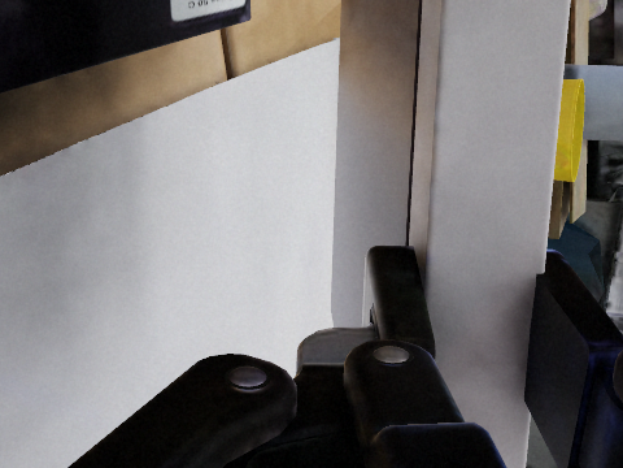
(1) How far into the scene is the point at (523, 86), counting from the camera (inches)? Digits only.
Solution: 5.8
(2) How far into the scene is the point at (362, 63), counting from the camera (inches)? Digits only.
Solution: 10.2
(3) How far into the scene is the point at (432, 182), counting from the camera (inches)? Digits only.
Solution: 5.9
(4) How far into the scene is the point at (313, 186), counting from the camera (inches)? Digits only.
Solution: 22.5
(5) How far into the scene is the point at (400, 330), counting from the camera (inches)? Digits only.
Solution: 5.3
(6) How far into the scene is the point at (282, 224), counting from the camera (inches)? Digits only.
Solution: 20.9
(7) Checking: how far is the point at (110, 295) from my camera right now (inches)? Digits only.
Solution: 14.5
